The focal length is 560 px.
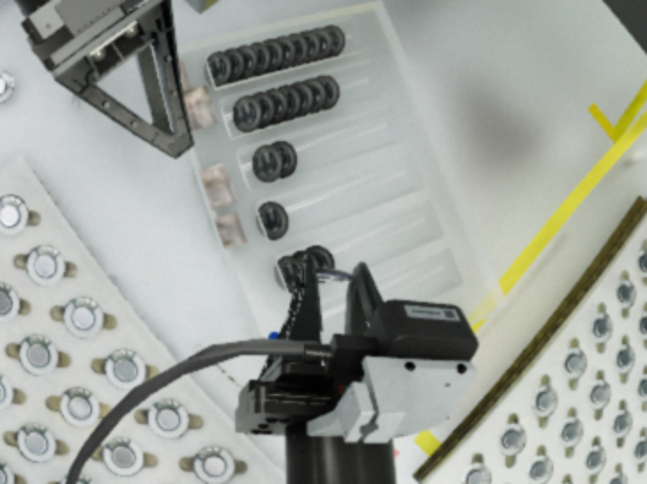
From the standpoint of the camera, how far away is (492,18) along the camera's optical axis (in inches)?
22.47

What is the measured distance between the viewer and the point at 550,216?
556 millimetres

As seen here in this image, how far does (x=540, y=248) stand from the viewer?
0.55 m

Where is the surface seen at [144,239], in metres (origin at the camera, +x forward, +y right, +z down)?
(0.455, -0.149, 0.001)

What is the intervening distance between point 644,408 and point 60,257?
0.58m

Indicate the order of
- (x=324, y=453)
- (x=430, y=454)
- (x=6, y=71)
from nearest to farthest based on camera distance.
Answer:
(x=324, y=453)
(x=6, y=71)
(x=430, y=454)

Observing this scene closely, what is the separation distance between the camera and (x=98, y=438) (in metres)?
0.21

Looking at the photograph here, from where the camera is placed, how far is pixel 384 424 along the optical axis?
0.20 m

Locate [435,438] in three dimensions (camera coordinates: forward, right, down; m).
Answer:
(0.495, 0.099, 0.185)

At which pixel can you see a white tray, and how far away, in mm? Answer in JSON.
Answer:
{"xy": [624, 258], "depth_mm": 537}

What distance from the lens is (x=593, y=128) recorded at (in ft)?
1.93

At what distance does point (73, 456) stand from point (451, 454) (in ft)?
1.03

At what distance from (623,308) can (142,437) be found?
1.550 ft

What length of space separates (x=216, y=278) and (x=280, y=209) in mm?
79

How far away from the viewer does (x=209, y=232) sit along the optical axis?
1.540 feet

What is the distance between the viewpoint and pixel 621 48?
0.62m

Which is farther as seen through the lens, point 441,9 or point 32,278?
point 441,9

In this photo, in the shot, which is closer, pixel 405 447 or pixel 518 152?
pixel 405 447
